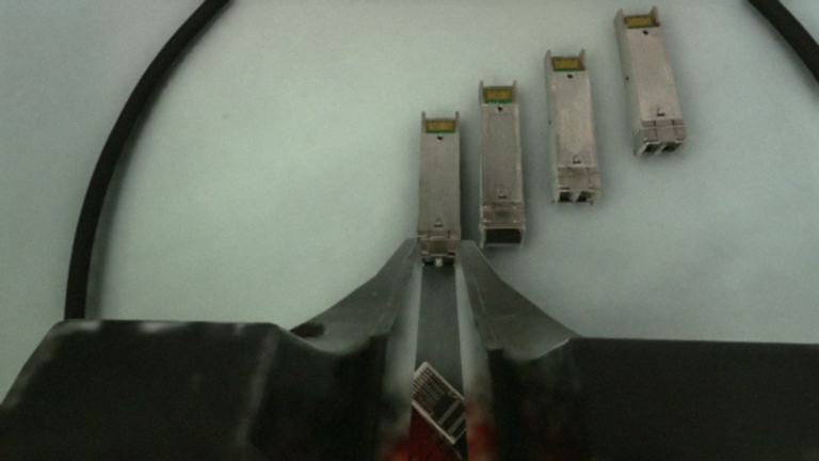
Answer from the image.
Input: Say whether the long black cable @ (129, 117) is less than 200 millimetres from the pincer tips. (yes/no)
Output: yes
